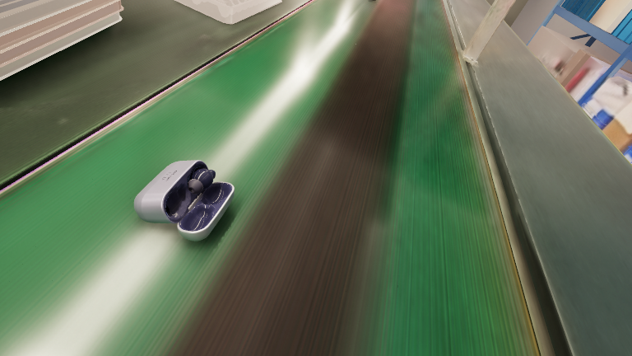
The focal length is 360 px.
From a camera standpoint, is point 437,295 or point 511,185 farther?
point 511,185

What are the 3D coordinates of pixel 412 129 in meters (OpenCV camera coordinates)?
(0.138, -0.069, 0.515)

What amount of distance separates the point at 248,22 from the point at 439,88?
0.372 m

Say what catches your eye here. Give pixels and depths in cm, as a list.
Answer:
- open earbud case (169, 189): 23.8 cm

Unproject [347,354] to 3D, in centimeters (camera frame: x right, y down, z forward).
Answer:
(2.0, 11.2, 22.9)

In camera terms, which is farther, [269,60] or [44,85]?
[269,60]

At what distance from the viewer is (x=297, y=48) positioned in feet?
1.966

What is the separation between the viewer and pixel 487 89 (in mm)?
811

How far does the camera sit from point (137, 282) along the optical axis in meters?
0.218

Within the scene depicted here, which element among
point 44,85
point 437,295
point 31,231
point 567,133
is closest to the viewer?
point 31,231

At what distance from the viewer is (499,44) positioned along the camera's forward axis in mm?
1318

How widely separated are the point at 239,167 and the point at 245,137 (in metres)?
0.050

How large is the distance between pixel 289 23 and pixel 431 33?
561 millimetres

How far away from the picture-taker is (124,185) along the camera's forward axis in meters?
0.269

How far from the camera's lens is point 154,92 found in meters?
0.361

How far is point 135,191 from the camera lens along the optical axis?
10.53 inches

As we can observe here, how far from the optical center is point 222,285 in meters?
0.235

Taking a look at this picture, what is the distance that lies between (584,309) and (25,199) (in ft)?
1.545
